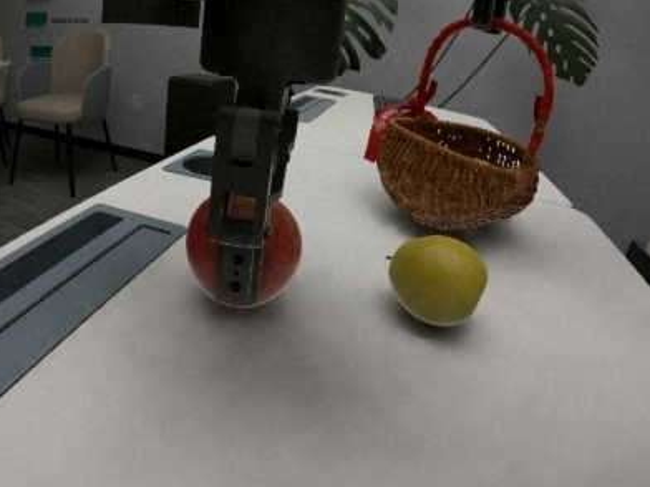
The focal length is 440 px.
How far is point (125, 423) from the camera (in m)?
0.176
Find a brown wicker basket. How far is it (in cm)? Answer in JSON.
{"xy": [438, 171], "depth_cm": 36.0}
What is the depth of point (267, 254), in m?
0.239
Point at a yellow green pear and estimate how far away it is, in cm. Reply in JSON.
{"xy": [450, 285], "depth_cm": 24.6}
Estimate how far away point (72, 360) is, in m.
0.207
